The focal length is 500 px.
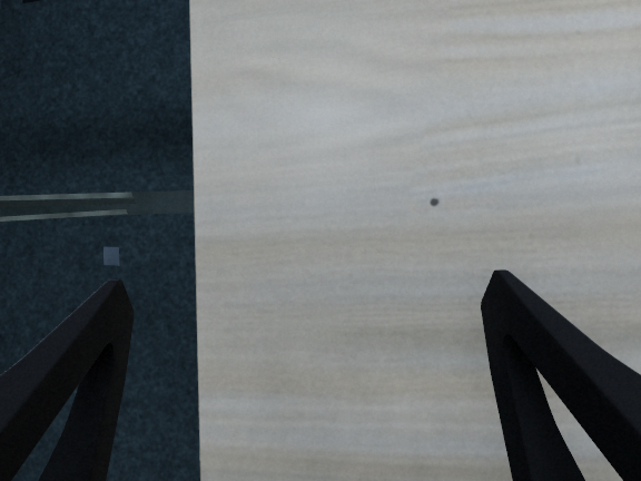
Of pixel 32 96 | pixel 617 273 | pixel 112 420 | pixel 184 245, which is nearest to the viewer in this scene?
pixel 112 420

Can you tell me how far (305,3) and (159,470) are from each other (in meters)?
0.84

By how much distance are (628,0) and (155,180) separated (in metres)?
0.80

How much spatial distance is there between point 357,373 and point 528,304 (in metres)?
0.09

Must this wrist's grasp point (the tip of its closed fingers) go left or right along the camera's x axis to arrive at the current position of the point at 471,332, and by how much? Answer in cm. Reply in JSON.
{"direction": "right", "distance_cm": 5.8}

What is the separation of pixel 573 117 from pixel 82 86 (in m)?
0.93

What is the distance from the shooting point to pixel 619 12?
181 millimetres

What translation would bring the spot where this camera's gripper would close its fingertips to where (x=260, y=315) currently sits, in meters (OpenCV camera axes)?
(-0.020, 0.017, 0.068)

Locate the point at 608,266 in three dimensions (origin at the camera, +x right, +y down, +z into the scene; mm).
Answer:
(99, 9, 176)

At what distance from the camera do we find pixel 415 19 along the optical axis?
0.19 meters

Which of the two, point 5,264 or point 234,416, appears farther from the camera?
point 5,264

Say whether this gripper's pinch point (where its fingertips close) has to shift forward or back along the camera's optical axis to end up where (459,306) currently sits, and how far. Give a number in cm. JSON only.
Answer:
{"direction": "forward", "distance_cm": 5.8}

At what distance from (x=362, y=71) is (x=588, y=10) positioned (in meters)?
0.08

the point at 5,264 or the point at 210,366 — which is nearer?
the point at 210,366

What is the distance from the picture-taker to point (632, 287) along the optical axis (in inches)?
6.88

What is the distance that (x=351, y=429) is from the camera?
0.604 feet

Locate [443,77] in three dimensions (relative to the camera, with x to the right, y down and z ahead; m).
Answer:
(0.046, -0.061, 0.188)

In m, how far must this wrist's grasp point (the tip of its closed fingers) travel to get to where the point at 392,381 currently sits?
0.08

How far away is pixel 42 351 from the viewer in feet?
0.30

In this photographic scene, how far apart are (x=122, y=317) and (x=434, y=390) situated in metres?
0.11

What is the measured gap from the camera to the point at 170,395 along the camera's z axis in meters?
0.84

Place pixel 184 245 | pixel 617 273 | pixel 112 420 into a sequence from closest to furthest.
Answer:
pixel 112 420 < pixel 617 273 < pixel 184 245

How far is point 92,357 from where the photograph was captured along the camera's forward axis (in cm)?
10.2

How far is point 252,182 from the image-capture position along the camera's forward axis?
0.20m

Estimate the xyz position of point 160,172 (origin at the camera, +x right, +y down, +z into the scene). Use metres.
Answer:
(-0.284, -0.122, 0.871)

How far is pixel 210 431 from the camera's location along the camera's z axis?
0.19m

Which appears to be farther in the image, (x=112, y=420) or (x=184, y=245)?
(x=184, y=245)
